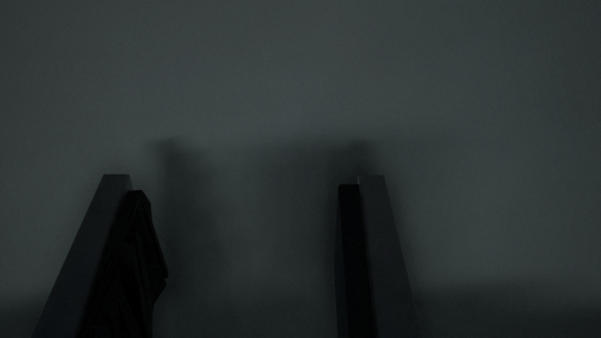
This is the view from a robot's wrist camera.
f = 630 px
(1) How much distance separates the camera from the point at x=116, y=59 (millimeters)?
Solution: 115 millimeters
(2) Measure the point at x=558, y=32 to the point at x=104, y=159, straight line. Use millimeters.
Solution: 87 millimeters
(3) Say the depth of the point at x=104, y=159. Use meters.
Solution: 0.118 meters
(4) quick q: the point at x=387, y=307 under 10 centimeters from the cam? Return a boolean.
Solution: True
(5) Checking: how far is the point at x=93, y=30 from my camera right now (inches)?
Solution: 4.5 inches
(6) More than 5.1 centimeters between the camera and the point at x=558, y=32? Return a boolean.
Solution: True
